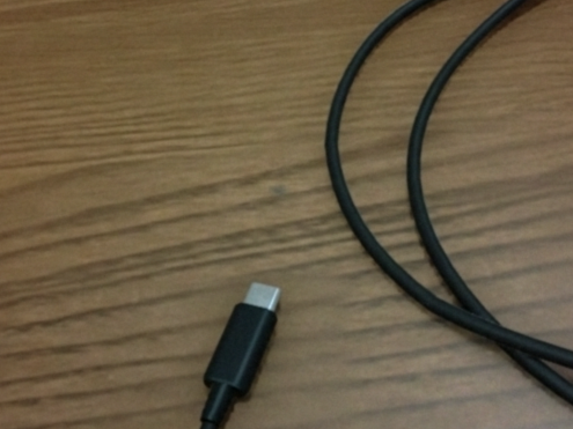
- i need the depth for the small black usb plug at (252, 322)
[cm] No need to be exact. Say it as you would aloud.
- nineteen centimetres
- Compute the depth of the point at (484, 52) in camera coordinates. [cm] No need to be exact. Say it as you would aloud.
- twenty-six centimetres
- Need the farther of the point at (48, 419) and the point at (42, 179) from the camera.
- the point at (42, 179)
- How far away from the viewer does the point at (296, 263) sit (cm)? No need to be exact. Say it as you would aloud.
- twenty-one centimetres
